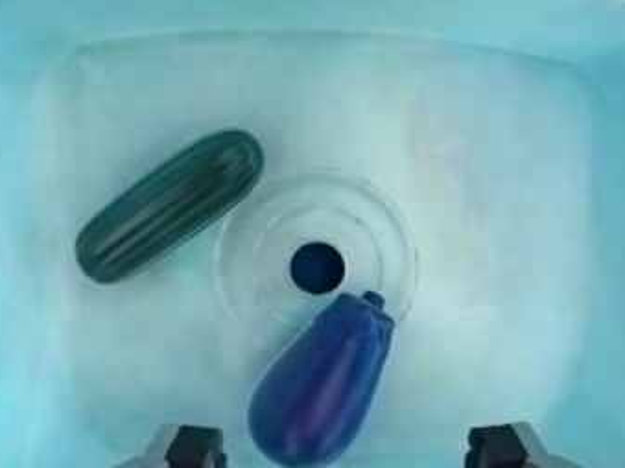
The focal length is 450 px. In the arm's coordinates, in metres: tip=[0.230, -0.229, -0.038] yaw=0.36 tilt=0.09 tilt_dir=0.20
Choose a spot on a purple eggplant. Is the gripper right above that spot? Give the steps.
Purple eggplant: pixel (330, 406)
Going straight down, the gripper lands at: (340, 418)
Gap right in the picture ≈ -0.003 m
Gap up in the picture ≈ 0.004 m
Picture right, in the arm's axes = (cos(yaw), sin(yaw)) = (cos(0.36), sin(0.36)) = (0.936, 0.352)
Picture up, in the arm's axes = (-sin(yaw), cos(yaw)) = (-0.352, 0.936)
Move = gap right × picture right + gap up × picture up = -0.003 × (0.936, 0.352) + 0.004 × (-0.352, 0.936) = (-0.004, 0.003) m
New position = tip + move = (0.230, -0.229) + (-0.004, 0.003) = (0.226, -0.226) m
Distance to move = √((-0.004)² + 0.003²) = 0.005 m
Lined up (within 0.02 m)? 0.005 < 0.02, so yes
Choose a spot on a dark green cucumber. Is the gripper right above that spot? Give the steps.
Dark green cucumber: pixel (146, 238)
Going straight down, the gripper lands at: (340, 418)
Gap right in the picture ≈ -0.053 m
Gap up in the picture ≈ 0.050 m
Picture right, in the arm's axes = (cos(yaw), sin(yaw)) = (cos(0.36), sin(0.36)) = (0.936, 0.352)
Picture up, in the arm's axes = (-sin(yaw), cos(yaw)) = (-0.352, 0.936)
Move = gap right × picture right + gap up × picture up = -0.053 × (0.936, 0.352) + 0.050 × (-0.352, 0.936) = (-0.067, 0.028) m
New position = tip + move = (0.230, -0.229) + (-0.067, 0.028) = (0.163, -0.201) m
Distance to move = √((-0.067)² + 0.028²) = 0.073 m
Lined up (within 0.02 m)? 0.073 ≥ 0.02, so no
